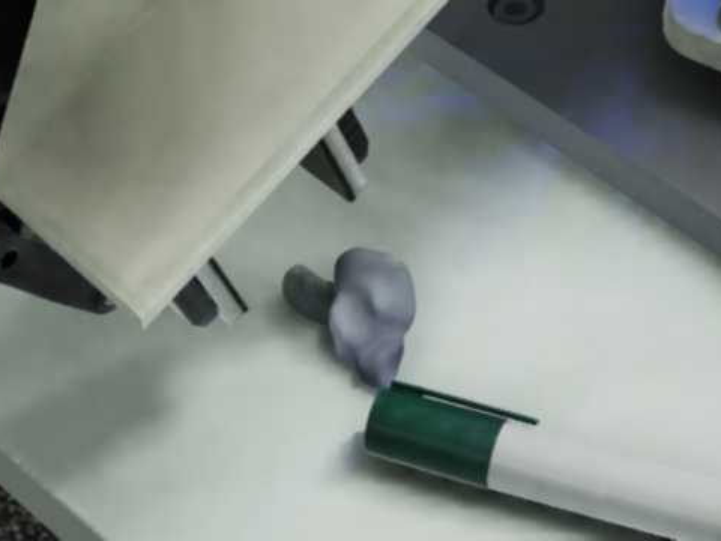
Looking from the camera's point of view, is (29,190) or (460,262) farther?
(460,262)

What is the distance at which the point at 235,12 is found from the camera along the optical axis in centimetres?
42.7

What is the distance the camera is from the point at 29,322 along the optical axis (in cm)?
66.6

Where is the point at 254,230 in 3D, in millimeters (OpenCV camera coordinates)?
(-30, -11, 684)

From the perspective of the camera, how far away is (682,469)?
61.8 cm

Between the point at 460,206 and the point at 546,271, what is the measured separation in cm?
3.5

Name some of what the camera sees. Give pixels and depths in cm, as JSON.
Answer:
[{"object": "green capped white marker", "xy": [622, 477], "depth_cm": 59.5}]

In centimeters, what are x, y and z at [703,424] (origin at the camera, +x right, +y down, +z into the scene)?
(8.9, 4.0, 62.7)

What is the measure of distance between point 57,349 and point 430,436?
4.50 inches

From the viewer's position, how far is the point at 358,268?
2.102 ft

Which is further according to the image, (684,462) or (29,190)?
(684,462)

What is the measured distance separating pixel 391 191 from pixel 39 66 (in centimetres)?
27.0

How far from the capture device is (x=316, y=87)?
1.398ft

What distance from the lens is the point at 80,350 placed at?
65.8 cm

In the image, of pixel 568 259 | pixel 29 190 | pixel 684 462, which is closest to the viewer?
pixel 29 190

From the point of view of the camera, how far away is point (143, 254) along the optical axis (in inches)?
16.53

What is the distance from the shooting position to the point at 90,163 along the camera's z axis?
42.2 cm
